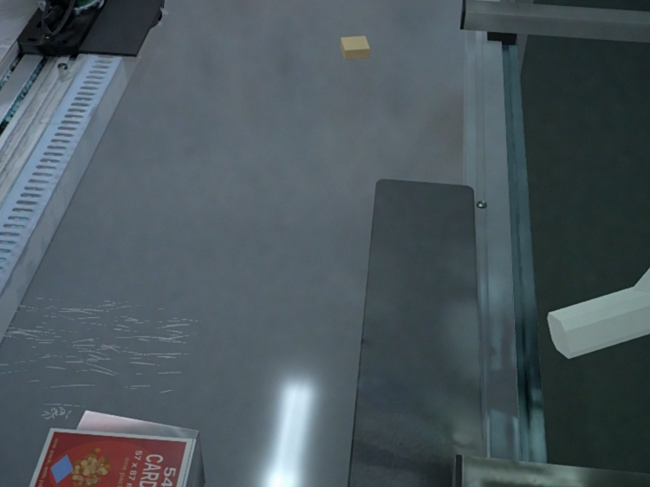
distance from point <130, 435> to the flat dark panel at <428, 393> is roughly 22.9 centimeters
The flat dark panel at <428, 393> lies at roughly 69.8 centimeters from the camera.
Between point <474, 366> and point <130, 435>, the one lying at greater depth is point <474, 366>.
